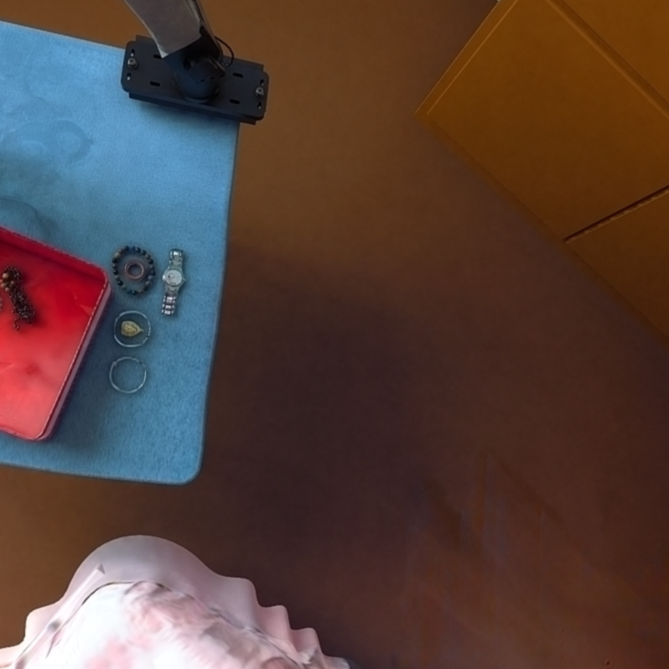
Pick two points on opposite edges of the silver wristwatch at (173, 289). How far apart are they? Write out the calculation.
Physical span ≈ 9.7 cm
Edges: (173, 316), (175, 248)
Span in the image = √((175 − 173)² + (316 − 248)²) = 68 px
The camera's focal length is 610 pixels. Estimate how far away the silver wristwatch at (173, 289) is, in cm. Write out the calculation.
Distance = focal length × physical span ÷ span in the image = 610 × 9.7 ÷ 68 = 87.0 cm
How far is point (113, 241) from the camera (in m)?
0.853
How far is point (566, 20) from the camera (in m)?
1.067
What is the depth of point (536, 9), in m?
1.086
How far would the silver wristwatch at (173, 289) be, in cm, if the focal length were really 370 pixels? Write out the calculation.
Distance = focal length × physical span ÷ span in the image = 370 × 9.7 ÷ 68 = 52.8 cm
